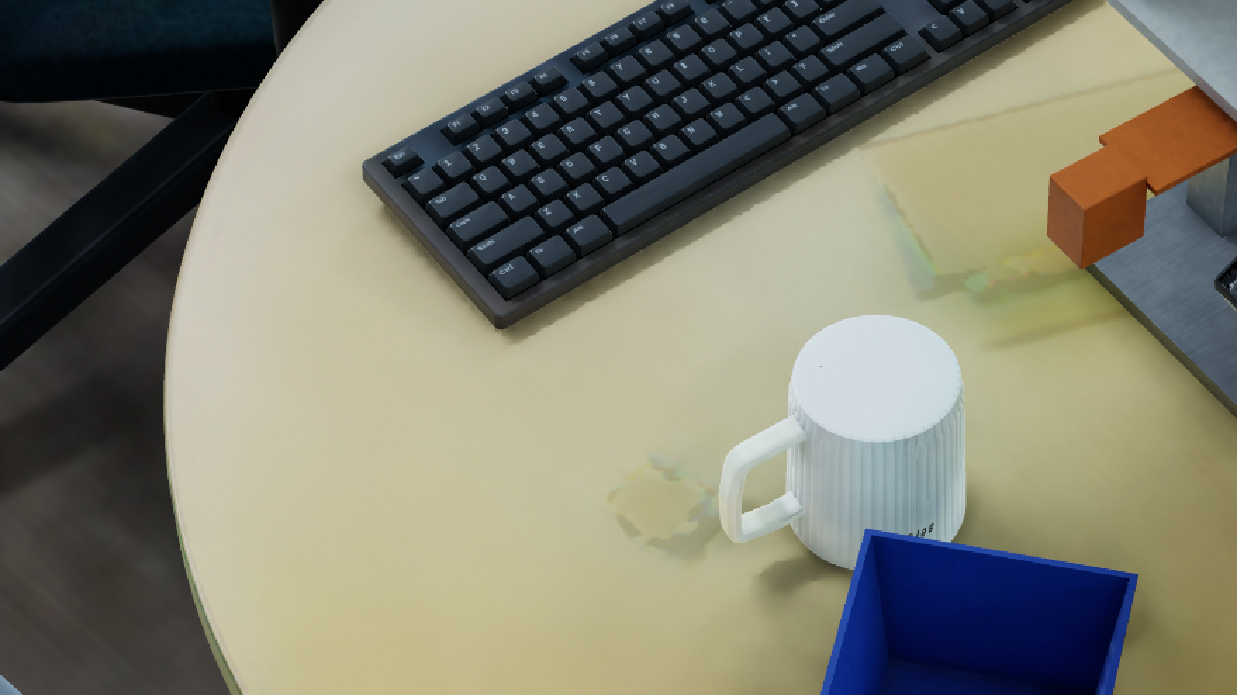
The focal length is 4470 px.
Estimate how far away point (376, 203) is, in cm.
236.5
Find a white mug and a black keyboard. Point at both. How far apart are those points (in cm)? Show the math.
White mug: at (888, 387), depth ≈ 214.3 cm
Black keyboard: at (552, 159), depth ≈ 234.9 cm
Gap across the image ≈ 20.5 cm
Depth gap = 234.9 - 214.3 = 20.6 cm
Total distance = sqrt(gap across the image^2 + depth gap^2) = sqrt(20.5^2 + 20.6^2) = 29.1 cm
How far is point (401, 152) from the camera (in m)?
2.345
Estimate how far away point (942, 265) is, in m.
2.326
